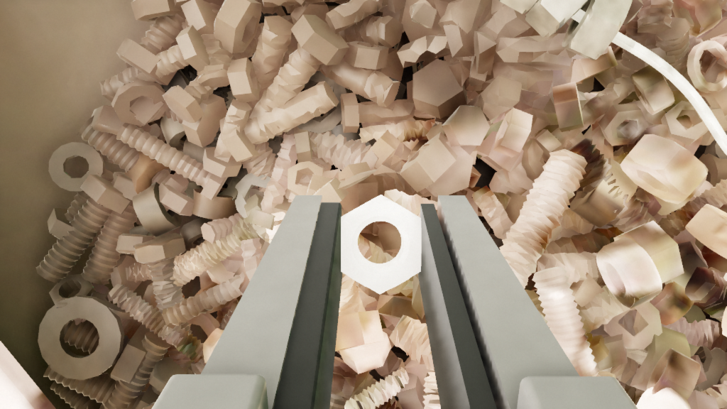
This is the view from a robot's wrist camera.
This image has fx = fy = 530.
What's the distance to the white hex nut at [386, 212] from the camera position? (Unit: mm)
78 millimetres

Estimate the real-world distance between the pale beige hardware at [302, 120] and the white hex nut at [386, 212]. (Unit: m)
0.068 metres

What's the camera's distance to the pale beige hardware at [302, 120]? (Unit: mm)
139 millimetres

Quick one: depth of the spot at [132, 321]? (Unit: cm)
15.4 centimetres

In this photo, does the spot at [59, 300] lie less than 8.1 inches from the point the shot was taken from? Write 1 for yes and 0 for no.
1

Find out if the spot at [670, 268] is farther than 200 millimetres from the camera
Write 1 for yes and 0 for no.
0

